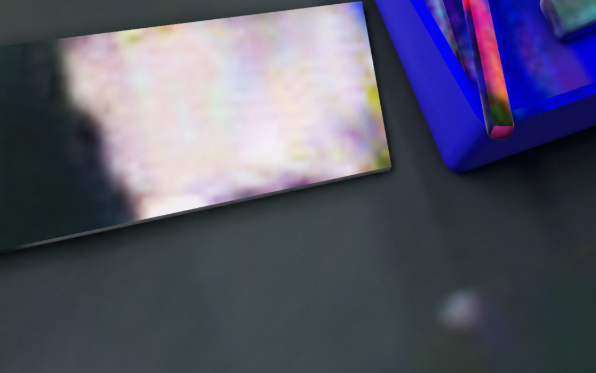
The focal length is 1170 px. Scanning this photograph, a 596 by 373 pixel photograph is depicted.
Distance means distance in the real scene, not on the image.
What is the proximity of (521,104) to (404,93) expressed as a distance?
0.037 meters

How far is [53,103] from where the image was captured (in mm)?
356

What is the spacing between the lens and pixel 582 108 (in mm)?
330

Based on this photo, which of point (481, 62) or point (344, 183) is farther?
point (344, 183)

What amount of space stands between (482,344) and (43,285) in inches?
5.15

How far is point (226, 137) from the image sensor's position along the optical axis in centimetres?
35.6

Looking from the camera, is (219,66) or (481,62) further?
(219,66)

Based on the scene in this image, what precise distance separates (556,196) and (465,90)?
0.064 meters

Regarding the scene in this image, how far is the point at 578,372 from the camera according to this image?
347mm

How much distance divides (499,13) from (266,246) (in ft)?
0.347

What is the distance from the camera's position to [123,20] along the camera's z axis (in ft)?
1.210

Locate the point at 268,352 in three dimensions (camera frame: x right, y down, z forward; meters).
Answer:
(-0.009, 0.049, 0.343)

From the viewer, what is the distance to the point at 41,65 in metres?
0.359

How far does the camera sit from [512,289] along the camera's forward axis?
35.3cm

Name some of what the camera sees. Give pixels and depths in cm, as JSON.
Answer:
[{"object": "red pen", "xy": [475, 10], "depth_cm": 32.8}, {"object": "flat rectangular slab", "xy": [244, 136], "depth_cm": 35.7}]

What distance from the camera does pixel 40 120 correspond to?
0.354m

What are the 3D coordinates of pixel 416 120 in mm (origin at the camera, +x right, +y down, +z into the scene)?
(37, -21, 366)
